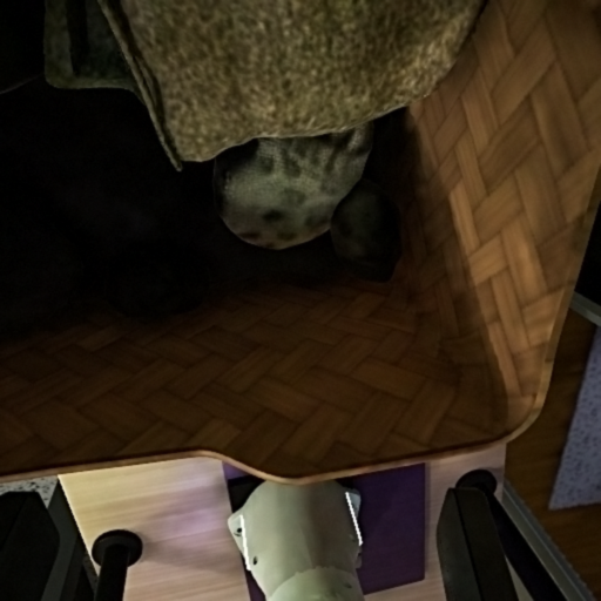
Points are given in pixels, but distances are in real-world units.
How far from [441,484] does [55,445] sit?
695 millimetres

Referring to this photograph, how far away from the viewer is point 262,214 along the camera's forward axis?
0.222m

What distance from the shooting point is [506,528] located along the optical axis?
2.217 ft

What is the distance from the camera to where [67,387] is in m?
0.209

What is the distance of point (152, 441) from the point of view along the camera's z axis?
0.589 feet

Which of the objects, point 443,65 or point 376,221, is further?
point 376,221

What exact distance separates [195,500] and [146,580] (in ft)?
0.533

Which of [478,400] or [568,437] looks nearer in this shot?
[478,400]

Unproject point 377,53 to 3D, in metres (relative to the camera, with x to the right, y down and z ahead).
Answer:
(0.026, -0.085, 0.167)

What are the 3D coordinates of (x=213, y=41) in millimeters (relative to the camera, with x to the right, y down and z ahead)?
(-28, -82, 155)

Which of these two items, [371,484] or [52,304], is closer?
[52,304]

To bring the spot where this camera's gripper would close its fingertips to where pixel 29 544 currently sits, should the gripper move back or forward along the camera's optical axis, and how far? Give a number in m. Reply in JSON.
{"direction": "back", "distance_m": 0.018}

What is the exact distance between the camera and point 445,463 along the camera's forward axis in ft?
2.429

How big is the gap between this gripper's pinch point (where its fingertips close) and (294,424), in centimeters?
7.0

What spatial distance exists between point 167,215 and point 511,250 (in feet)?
0.523

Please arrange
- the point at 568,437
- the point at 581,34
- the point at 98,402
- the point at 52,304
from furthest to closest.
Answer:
the point at 568,437 → the point at 52,304 → the point at 98,402 → the point at 581,34

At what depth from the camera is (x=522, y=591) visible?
167.2 cm

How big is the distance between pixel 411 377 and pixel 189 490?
1.819 ft

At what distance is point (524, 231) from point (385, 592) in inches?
33.43

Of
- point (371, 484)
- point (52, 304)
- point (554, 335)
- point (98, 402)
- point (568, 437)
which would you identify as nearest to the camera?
point (554, 335)

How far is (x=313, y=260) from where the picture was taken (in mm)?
268

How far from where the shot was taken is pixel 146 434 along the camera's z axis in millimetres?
183

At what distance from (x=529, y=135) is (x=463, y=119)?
0.045 m

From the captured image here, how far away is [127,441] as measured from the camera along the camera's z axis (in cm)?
18.0

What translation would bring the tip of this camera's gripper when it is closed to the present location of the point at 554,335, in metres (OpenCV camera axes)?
(0.092, -0.028, 0.037)

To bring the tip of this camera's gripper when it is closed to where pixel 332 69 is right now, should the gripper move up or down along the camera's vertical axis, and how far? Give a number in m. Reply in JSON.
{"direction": "up", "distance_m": 0.117}

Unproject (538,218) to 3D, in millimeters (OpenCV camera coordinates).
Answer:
(76, -26, 156)
